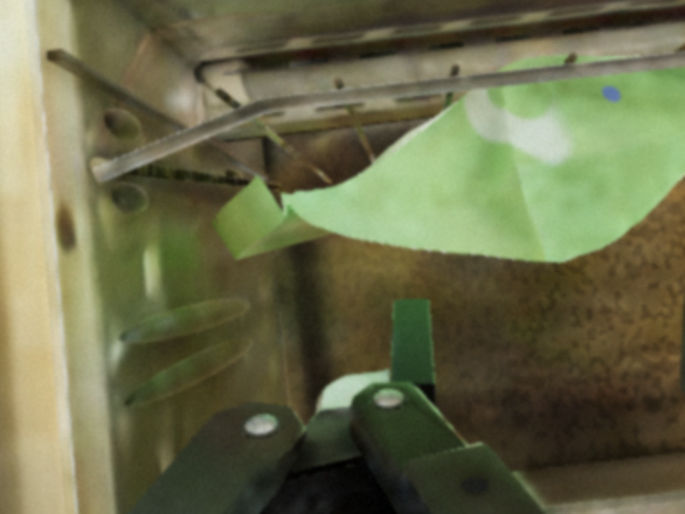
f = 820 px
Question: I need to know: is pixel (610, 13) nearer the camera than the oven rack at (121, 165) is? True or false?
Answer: false

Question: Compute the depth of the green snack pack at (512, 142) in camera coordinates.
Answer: 132 mm

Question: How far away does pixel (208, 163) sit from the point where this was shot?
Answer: 242 mm

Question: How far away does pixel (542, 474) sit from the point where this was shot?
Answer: 324 mm

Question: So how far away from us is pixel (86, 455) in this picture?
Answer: 137 mm

